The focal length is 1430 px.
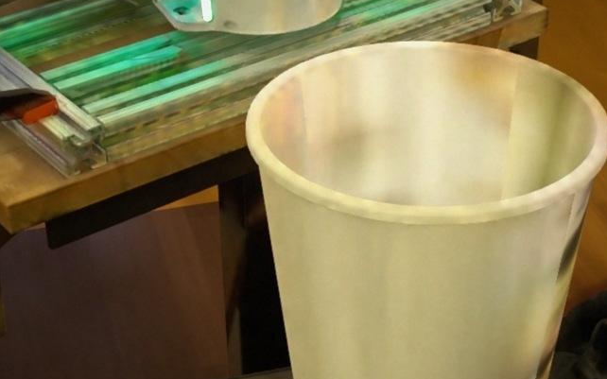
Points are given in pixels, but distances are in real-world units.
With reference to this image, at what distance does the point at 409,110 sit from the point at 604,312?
67.5 cm

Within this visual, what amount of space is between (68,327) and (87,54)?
3.010 ft

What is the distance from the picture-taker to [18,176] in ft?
3.851

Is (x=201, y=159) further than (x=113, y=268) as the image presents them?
No

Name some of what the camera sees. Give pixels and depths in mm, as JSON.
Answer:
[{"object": "white cup", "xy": [473, 255], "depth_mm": 314}]

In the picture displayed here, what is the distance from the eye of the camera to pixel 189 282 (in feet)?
7.516

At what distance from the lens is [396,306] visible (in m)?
0.324

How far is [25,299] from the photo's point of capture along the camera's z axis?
7.410 ft

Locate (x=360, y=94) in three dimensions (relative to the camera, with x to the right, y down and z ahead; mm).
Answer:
(15, -25, 379)

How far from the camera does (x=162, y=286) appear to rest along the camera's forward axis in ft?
7.484

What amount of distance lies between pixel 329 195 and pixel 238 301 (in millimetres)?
1128

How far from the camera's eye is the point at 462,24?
137.6 cm

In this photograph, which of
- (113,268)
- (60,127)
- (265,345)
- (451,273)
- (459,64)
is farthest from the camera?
(113,268)

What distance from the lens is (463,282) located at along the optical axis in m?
0.319

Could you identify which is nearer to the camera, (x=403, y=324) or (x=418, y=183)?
(x=403, y=324)

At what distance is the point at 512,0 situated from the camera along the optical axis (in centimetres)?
140.4

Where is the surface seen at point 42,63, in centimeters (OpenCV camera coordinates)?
(-24.2, -11.6, 134.0)

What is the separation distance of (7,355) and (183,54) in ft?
3.246
